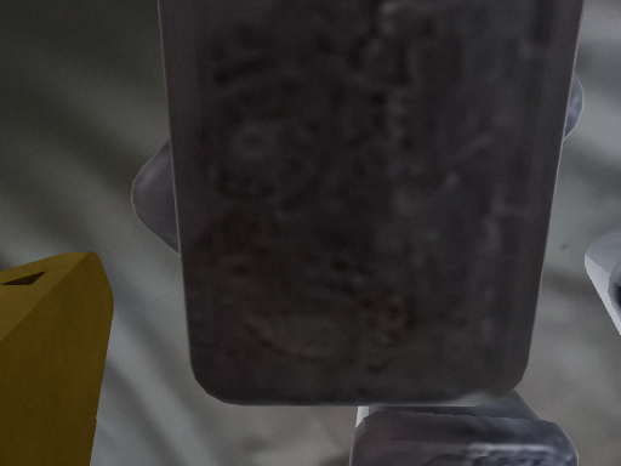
Please give distance of the spot at (x=280, y=11) from the spot at (x=443, y=411).
1: 174 mm 2: 68 mm 3: 278 mm 4: 109 mm
1
Measure the spot at (x=468, y=124) to the spot at (x=216, y=16), straight line.
1: 61 mm 2: 39 mm
1
How far back from the lens is the spot at (x=450, y=12)?
1: 232 mm 2: 54 mm 3: 112 mm
3
